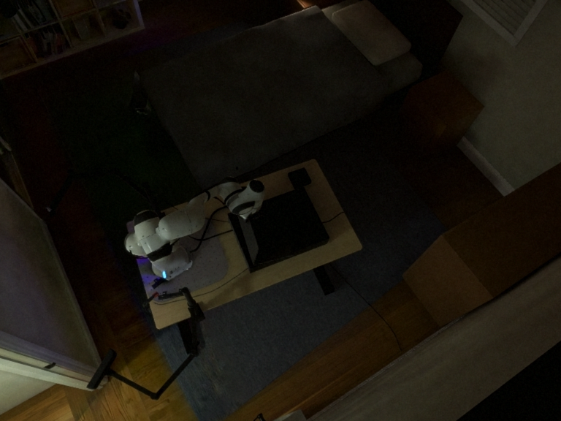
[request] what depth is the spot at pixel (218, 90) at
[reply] 339cm.
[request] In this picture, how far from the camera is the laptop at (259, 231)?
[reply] 239cm.
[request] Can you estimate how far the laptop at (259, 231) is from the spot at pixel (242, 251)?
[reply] 15cm.
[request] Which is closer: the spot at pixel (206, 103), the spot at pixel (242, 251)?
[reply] The spot at pixel (242, 251).
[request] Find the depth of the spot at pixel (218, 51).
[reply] 358cm.
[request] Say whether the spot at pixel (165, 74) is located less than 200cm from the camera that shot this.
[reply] No.
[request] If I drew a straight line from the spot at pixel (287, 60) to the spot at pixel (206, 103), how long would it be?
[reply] 80cm.
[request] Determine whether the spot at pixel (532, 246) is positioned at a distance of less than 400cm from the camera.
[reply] Yes.
